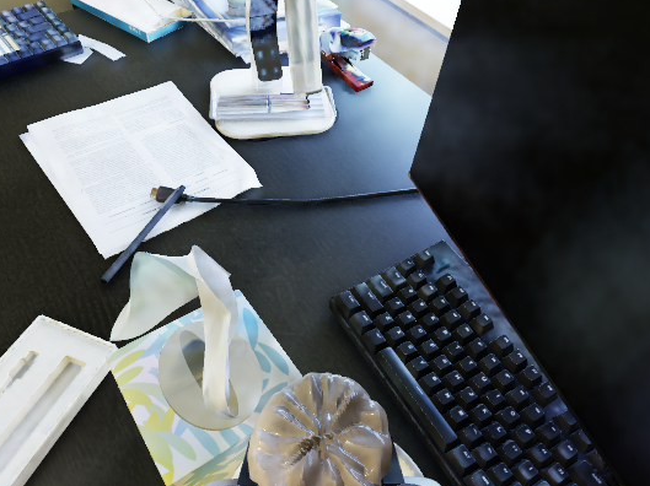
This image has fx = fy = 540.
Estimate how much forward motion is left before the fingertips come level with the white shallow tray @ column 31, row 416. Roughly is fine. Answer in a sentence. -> Projected onto the approach axis, the distance from the fingertips to the white shallow tray @ column 31, row 416 comes to 0.28 meters.
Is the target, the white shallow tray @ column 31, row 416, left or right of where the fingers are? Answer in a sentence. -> Relative to my fingers, the white shallow tray @ column 31, row 416 is on my left.
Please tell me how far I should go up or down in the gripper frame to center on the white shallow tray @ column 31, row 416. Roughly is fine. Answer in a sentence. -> The TCP, moving up or down in the gripper frame to center on the white shallow tray @ column 31, row 416, needs to go 0.10 meters down.
